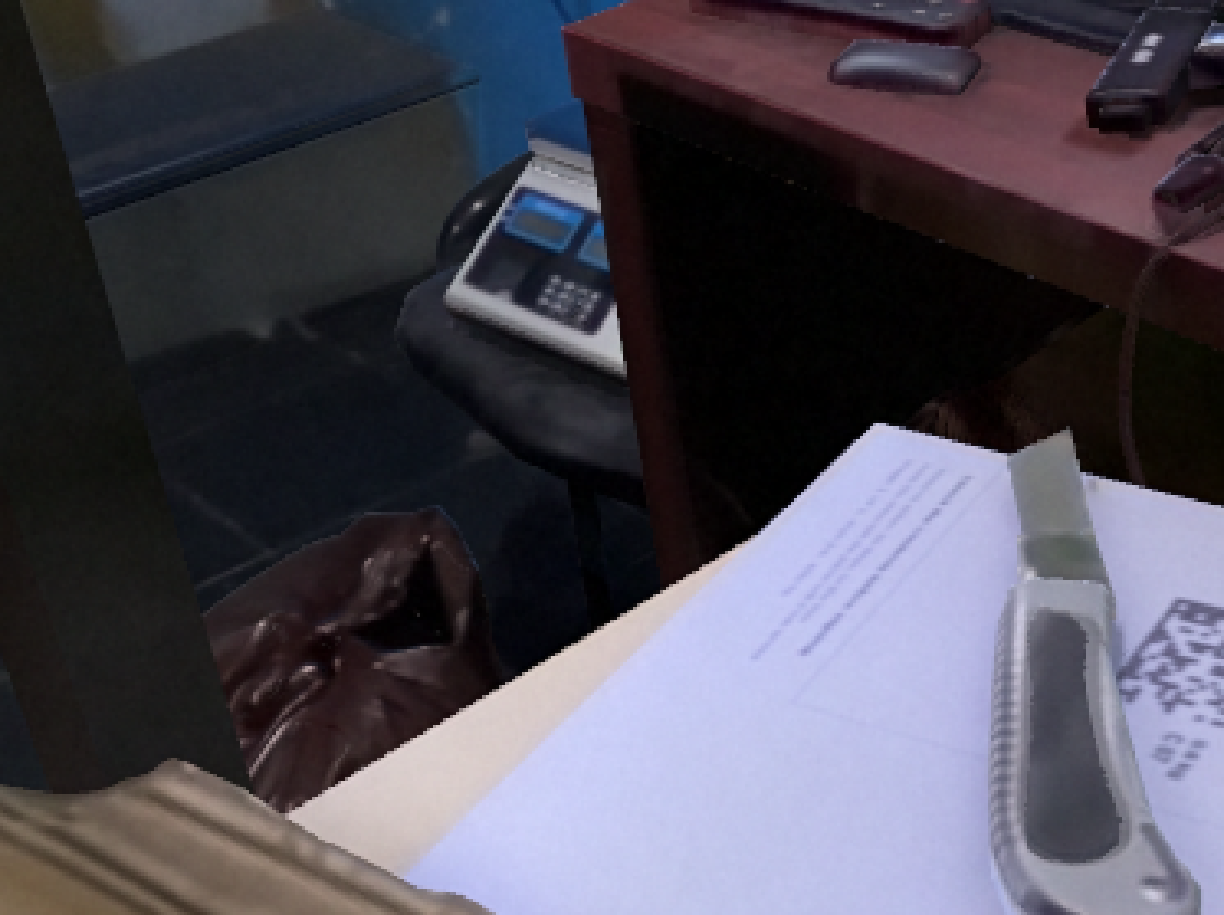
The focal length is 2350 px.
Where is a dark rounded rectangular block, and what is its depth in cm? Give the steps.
Pixel: (884, 73)
Edges: (833, 61), (977, 74)
Size in the image = √((977 - 833)² + (74 - 61)²) = 145 px
Physical size ≈ 5.7 cm
Distance = focal length × physical size / size in the image = 2350 × 5.7 / 145 = 92.4 cm
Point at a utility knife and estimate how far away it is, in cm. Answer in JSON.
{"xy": [1064, 910], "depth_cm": 44.4}
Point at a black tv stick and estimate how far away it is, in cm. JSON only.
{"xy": [1163, 77], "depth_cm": 87.3}
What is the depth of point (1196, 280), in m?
0.794
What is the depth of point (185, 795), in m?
0.484
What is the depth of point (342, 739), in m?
1.340
